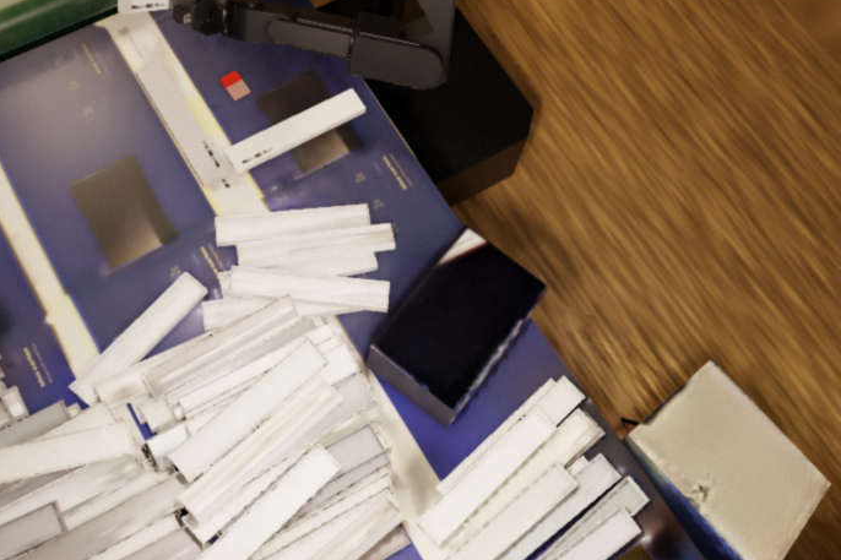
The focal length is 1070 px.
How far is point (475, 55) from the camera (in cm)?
282.2
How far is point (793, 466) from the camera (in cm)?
212.4
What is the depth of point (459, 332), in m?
1.90
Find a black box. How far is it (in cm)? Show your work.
Pixel: (448, 338)
Endpoints: (403, 394), (507, 256)
Size in the image = √((507 − 403)² + (394 − 256)²) = 173 px
True size ≈ 31.8 cm
Distance = focal length × true size / size in the image = 1070 × 31.8 / 173 = 196.7 cm
